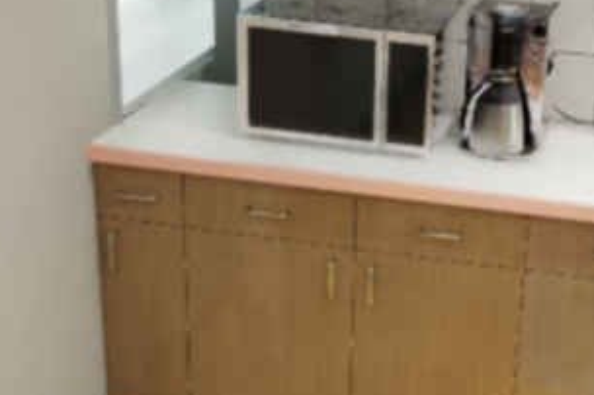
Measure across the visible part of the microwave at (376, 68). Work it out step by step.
Real span ≈ 61.5 cm
Opposite edges: (236, 54), (462, 78)
Span in the image = √((462 - 236)² + (78 - 54)²) = 227 px
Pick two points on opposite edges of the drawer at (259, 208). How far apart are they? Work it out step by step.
Real span ≈ 44.5 cm
Opposite edges: (183, 199), (355, 220)
Span in the image = √((355 - 183)² + (220 - 199)²) = 173 px
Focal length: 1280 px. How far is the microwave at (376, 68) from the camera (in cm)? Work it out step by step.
Distance = focal length · real span / span in the image = 1280 · 61.5 / 227 = 346.8 cm
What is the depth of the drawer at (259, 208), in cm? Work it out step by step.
Distance = focal length · real span / span in the image = 1280 · 44.5 / 173 = 329.2 cm
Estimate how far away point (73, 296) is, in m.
3.23
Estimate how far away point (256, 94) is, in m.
3.25
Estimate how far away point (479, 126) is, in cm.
327.3
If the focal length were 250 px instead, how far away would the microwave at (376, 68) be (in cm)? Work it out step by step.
Distance = focal length · real span / span in the image = 250 · 61.5 / 227 = 67.7 cm
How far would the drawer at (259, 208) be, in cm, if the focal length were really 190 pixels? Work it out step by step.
Distance = focal length · real span / span in the image = 190 · 44.5 / 173 = 48.9 cm
